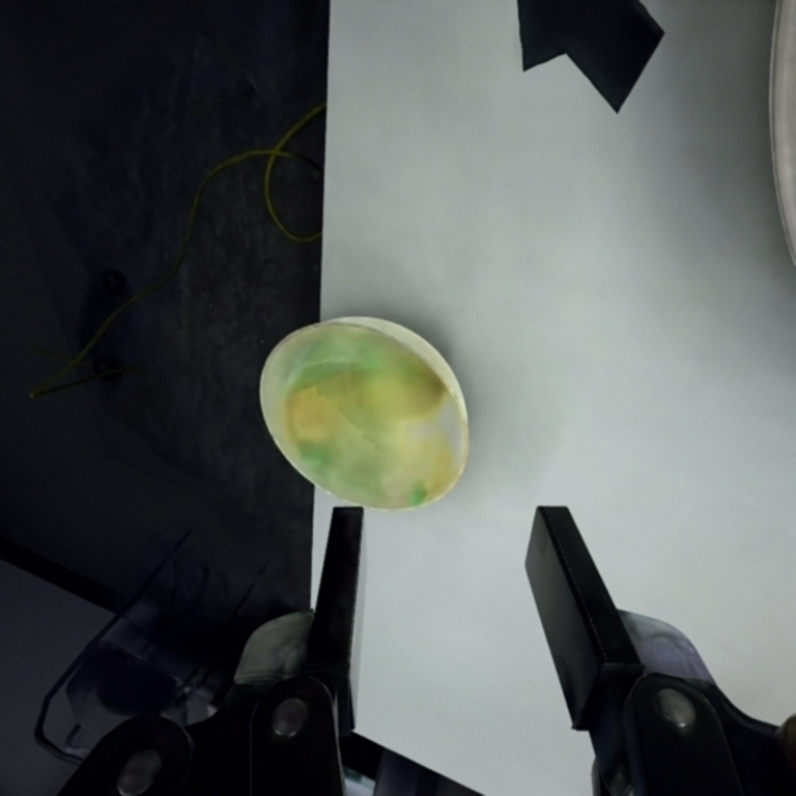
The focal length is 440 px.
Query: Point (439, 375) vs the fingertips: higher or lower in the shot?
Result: Higher
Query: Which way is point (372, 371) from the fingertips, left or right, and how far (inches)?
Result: 0.9 inches left
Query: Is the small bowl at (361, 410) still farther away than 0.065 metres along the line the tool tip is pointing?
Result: Yep
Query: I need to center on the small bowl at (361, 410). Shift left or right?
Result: Left
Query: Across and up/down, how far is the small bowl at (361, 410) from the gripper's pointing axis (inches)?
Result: 1.1 inches left / 1.0 inches down
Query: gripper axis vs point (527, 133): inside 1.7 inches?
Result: Nope
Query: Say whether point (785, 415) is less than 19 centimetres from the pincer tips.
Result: Yep
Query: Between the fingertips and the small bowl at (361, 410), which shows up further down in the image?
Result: The fingertips
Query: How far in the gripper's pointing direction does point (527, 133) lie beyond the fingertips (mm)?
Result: Around 75 millimetres
